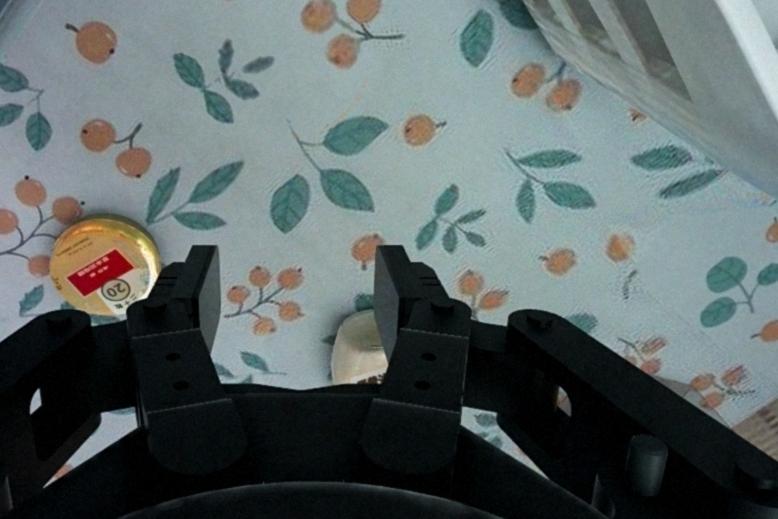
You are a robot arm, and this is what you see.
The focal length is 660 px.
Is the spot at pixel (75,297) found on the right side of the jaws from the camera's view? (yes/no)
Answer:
No.
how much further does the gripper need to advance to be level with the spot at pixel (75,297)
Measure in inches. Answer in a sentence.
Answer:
That'd be 10.5 in.
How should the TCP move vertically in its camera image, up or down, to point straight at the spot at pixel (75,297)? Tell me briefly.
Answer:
Down, in the camera frame.
